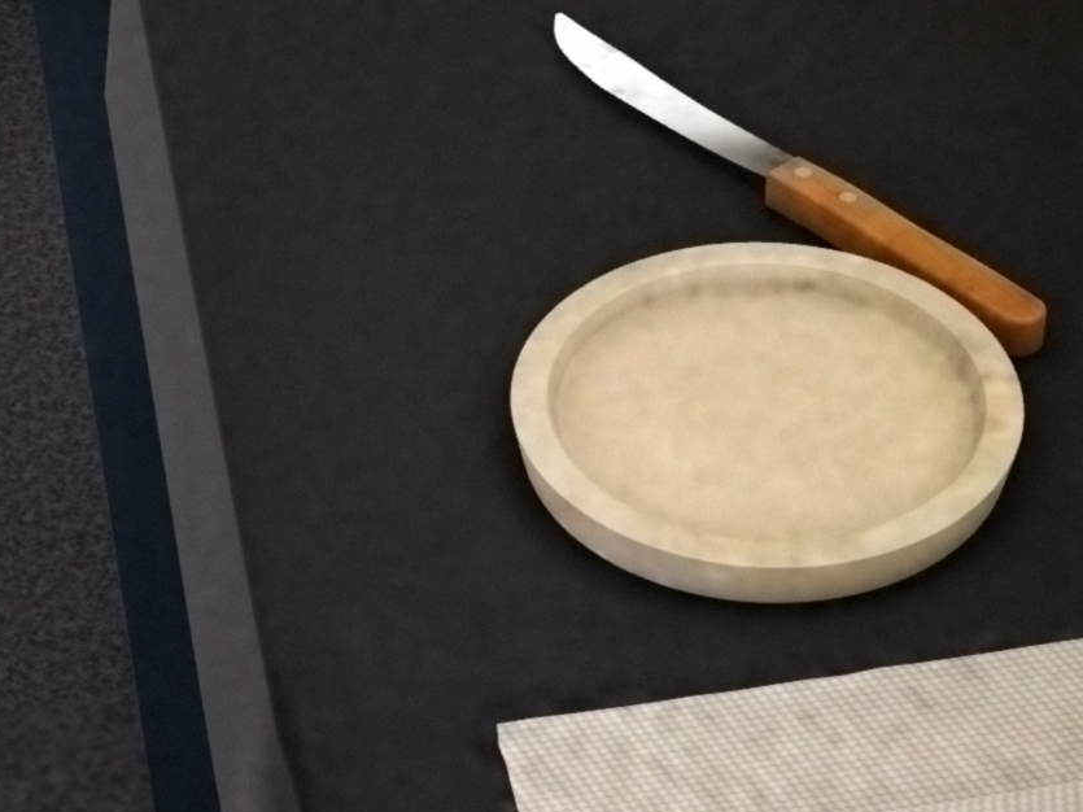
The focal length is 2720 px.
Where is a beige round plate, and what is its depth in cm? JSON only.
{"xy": [728, 410], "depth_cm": 69.4}
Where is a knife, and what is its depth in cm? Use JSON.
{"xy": [912, 252], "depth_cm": 73.4}
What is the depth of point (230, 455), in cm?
70.4
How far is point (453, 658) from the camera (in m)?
0.641
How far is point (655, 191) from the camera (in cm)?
78.5
